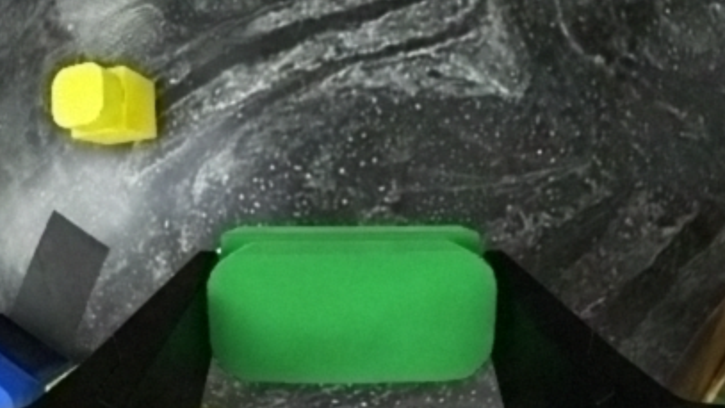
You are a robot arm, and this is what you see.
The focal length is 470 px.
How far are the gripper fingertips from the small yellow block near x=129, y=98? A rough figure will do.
16 centimetres
